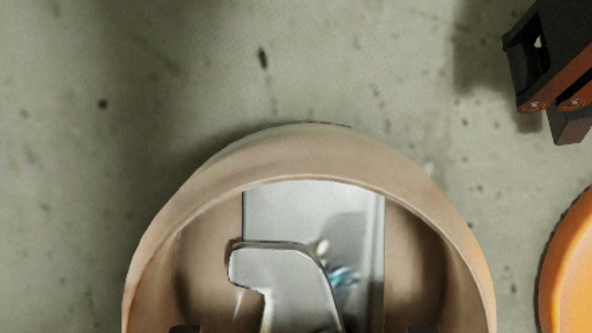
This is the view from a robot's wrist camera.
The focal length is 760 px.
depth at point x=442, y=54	0.22 m
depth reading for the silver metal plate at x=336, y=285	0.22 m
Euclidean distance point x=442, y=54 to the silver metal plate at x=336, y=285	0.07 m
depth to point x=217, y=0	0.21 m
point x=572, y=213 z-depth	0.22 m
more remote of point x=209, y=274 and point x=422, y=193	Point x=209, y=274
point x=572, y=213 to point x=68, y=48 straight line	0.15 m
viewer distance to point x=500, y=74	0.22 m
